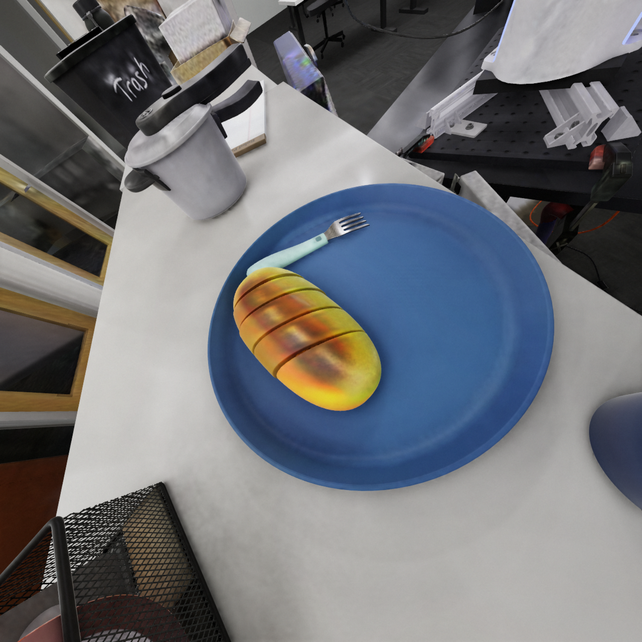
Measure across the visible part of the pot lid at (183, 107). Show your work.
Real size: about 20.4 cm
Edges: (126, 163), (244, 48)
Size in the image = sqrt((244 - 126)^2 + (163 - 48)^2) = 165 px
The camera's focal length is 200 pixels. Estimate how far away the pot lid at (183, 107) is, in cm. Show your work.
Depth = focal length * real size / size in the image = 200 * 20.4 / 165 = 24.7 cm
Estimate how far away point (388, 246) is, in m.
0.18
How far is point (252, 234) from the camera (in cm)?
25.7
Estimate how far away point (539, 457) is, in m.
0.10
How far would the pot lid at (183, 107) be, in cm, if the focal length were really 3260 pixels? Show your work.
Depth = focal length * real size / size in the image = 3260 * 20.4 / 165 = 403.1 cm
